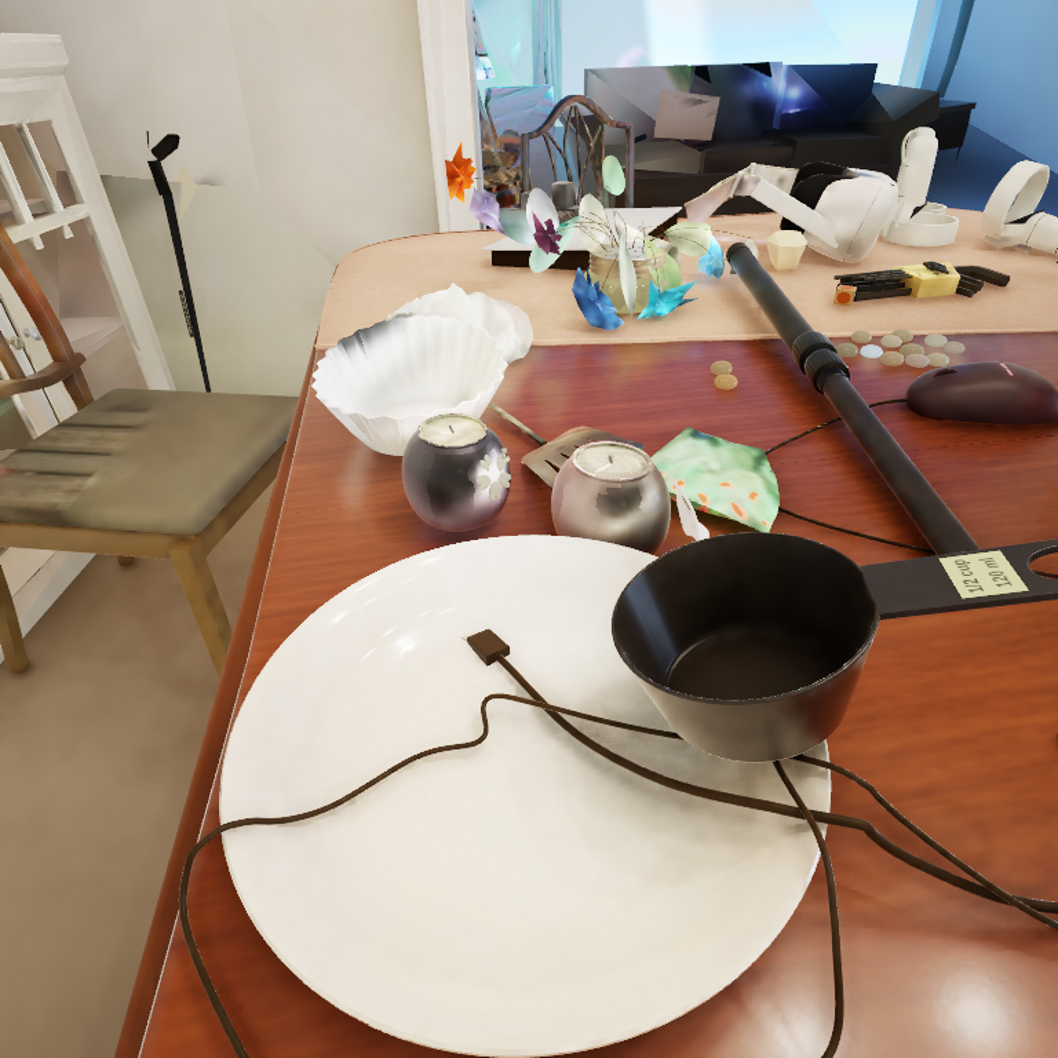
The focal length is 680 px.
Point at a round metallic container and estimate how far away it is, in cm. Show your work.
Pixel: (613, 480)
Endpoints: (555, 481), (670, 505)
Size in the image = √((670 - 555)² + (505 - 481)²) = 117 px
Physical size ≈ 6.2 cm
Depth = focal length × physical size / size in the image = 680 × 6.2 / 117 = 36.0 cm
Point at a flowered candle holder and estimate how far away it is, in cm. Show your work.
Pixel: (456, 484)
Endpoints: (456, 413), (456, 531)
Size in the image = 531 - 413 = 118 px
Physical size ≈ 7.1 cm
Depth = focal length × physical size / size in the image = 680 × 7.1 / 118 = 40.9 cm
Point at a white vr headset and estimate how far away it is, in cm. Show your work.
Pixel: (856, 199)
Endpoints: (722, 180), (884, 223)
Size in the image = √((884 - 722)² + (223 - 180)²) = 168 px
Physical size ≈ 20.2 cm
Depth = focal length × physical size / size in the image = 680 × 20.2 / 168 = 81.8 cm
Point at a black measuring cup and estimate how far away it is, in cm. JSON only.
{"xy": [773, 638], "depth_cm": 27.8}
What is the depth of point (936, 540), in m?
0.370
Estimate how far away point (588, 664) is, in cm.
31.5
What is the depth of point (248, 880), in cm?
20.9
